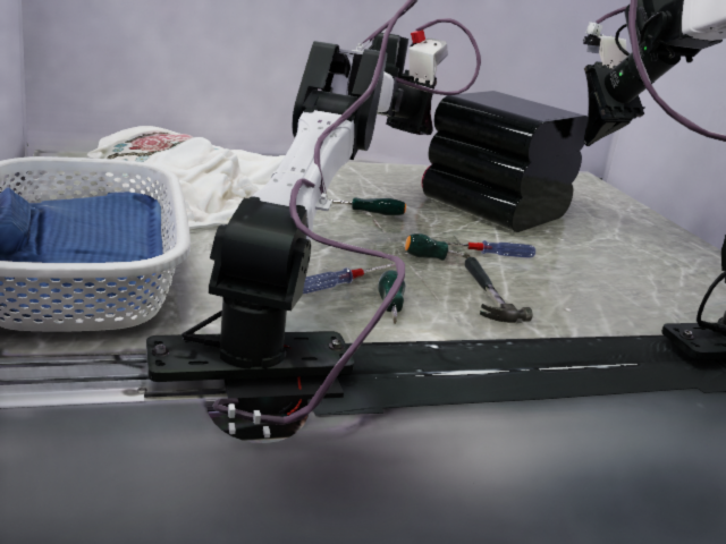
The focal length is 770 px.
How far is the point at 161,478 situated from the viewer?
61.5cm

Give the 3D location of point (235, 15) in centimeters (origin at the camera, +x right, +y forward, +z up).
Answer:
(-23.0, 138.2, 46.4)

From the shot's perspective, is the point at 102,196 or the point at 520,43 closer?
the point at 102,196

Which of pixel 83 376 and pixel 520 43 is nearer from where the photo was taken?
pixel 83 376

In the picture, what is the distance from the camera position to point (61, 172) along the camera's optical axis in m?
1.249

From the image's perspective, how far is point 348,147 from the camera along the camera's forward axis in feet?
2.930

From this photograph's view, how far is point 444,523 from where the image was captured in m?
0.612

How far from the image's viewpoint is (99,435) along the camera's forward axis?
0.653 m

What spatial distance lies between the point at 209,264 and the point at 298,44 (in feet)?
1.972

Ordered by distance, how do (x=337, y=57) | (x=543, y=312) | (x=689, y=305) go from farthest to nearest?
(x=689, y=305)
(x=543, y=312)
(x=337, y=57)

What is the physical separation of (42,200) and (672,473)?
0.838 m

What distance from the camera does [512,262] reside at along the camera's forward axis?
3.757 ft

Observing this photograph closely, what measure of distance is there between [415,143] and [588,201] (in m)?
0.360

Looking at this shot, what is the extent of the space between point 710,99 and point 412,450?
3.488 feet

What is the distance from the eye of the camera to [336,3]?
1.412 metres

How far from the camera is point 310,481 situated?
0.636 metres

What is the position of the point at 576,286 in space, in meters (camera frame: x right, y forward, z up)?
(0.306, 1.094, -0.020)
